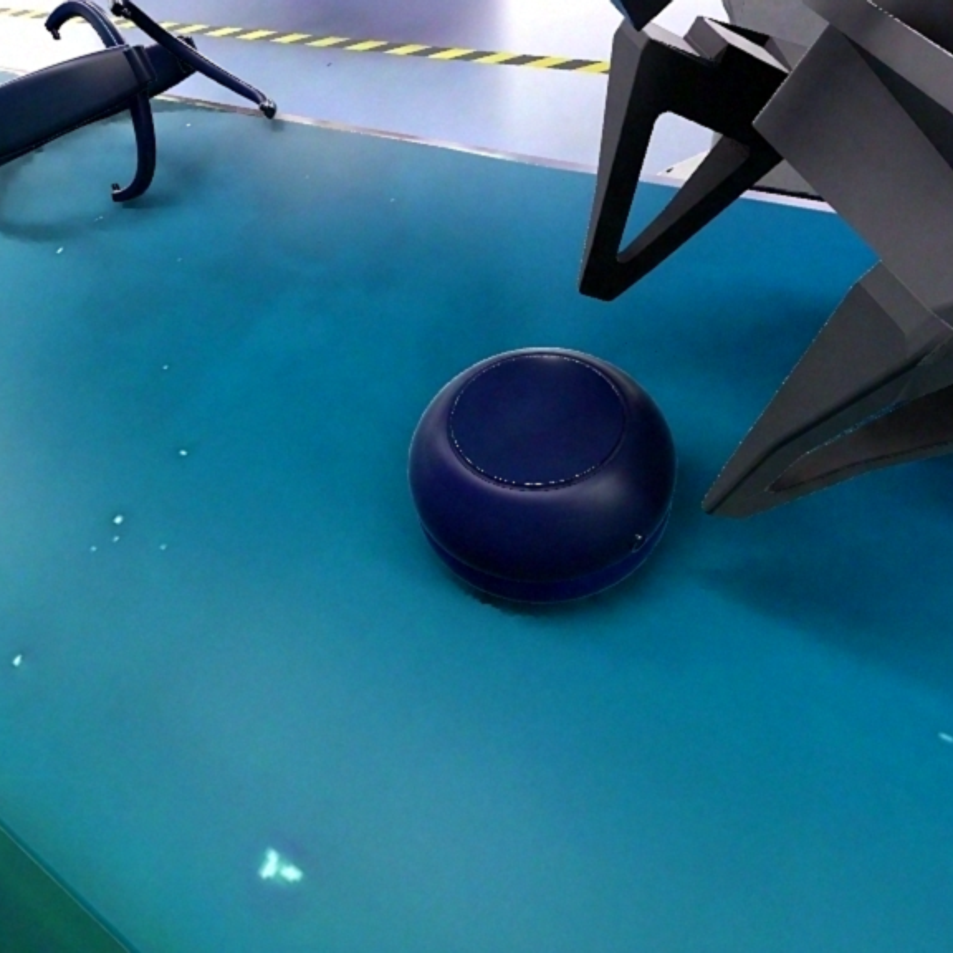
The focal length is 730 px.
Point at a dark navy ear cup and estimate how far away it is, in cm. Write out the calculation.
Pixel: (490, 462)
Edge pixels: (409, 464), (674, 486)
Apparent size = sqrt((674 - 409)^2 + (486 - 464)^2) = 266 px
Real size: about 7.5 cm
Distance from the camera = focal length * real size / apparent size = 730 * 7.5 / 266 = 20.6 cm
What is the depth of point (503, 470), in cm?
20.0
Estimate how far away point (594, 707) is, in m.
0.202
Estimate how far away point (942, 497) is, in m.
0.220
